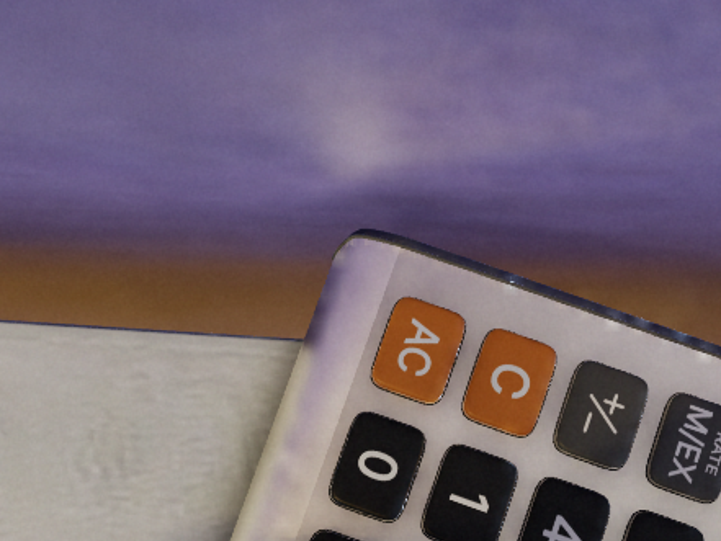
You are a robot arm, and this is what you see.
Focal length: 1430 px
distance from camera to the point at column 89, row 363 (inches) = 8.5
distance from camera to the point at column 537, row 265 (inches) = 10.7
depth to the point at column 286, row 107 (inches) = 6.8
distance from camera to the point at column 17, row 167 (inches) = 8.1
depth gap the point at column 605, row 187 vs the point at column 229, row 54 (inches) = 2.2
